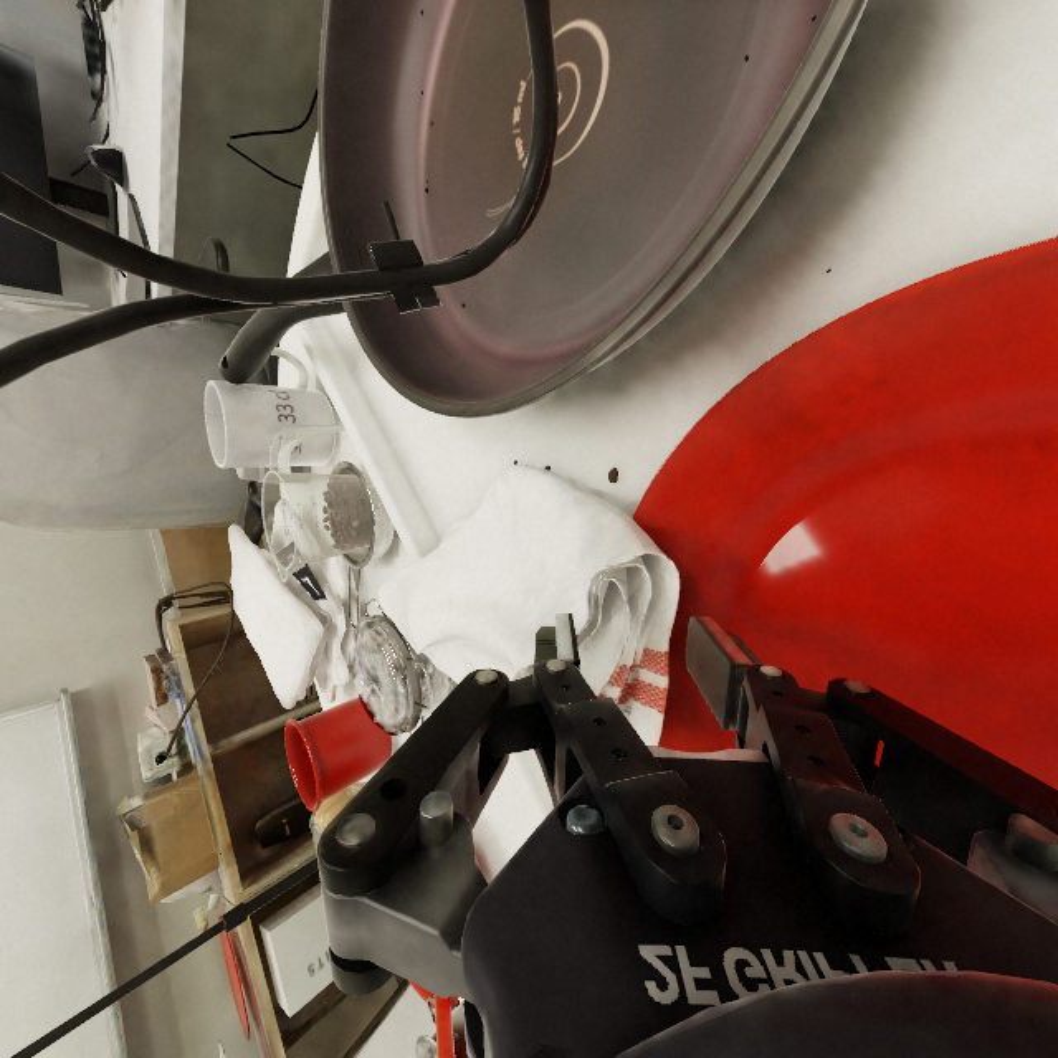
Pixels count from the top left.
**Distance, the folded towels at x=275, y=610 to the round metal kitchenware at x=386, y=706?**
~210 mm

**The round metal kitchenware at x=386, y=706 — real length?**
~96 mm

